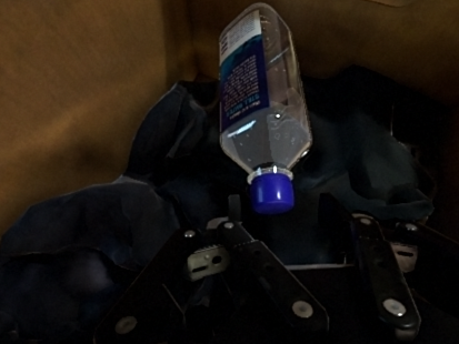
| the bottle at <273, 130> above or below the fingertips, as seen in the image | above |
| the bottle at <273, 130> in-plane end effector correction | left 0.3cm; up 4.8cm |
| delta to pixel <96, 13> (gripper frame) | left 12.2cm; up 12.3cm; forward 4.4cm |
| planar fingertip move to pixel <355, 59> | right 9.6cm; up 10.4cm |
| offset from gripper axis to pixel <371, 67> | right 11.3cm; up 9.6cm |
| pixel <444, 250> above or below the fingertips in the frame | below |
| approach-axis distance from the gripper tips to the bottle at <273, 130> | 1.3cm |
